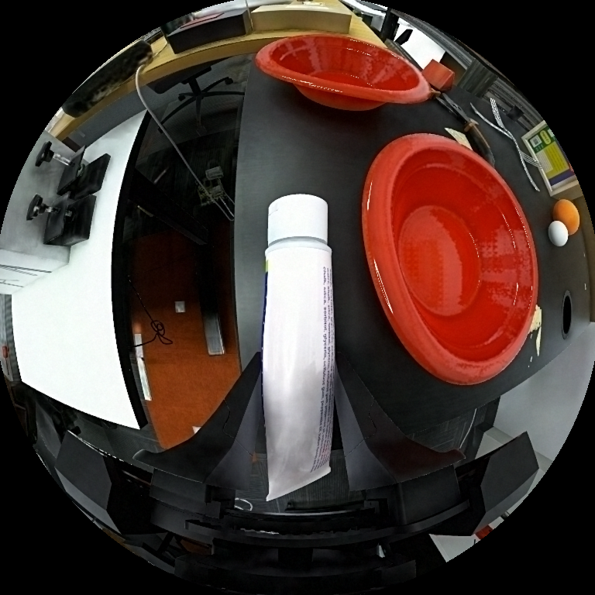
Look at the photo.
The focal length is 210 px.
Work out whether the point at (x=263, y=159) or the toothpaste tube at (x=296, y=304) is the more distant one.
point at (x=263, y=159)

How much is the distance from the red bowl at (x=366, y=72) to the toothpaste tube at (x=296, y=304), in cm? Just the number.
29.4

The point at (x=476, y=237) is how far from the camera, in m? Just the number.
0.137

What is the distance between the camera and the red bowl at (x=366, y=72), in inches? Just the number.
5.4

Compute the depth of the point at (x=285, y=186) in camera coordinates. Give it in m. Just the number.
0.143

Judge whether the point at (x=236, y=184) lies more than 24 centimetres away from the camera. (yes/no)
No

